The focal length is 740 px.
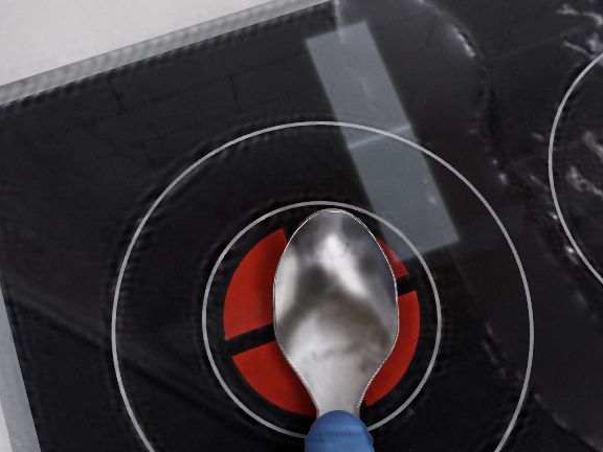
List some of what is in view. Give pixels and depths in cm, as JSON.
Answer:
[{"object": "spoon", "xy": [312, 324], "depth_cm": 18.8}]

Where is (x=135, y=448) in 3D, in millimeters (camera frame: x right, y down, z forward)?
(-41, 54, 182)

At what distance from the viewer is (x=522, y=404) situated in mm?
184

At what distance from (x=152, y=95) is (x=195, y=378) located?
79 millimetres

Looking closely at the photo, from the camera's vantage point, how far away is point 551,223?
0.197m

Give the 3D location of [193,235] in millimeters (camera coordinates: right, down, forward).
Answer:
(-29, 3, 197)

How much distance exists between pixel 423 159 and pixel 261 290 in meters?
0.057

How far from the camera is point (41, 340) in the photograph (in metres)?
0.189

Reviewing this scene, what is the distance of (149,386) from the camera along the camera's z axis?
186 mm

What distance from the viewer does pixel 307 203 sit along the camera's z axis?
0.199 metres

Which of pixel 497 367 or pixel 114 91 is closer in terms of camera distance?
pixel 497 367

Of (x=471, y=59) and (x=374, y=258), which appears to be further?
(x=471, y=59)

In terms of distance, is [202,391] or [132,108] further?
[132,108]

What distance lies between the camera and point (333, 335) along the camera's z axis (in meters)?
0.187

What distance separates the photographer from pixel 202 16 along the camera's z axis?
219 millimetres

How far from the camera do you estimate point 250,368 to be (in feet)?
0.613

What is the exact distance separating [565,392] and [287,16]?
127 mm

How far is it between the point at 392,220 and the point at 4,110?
0.365 feet
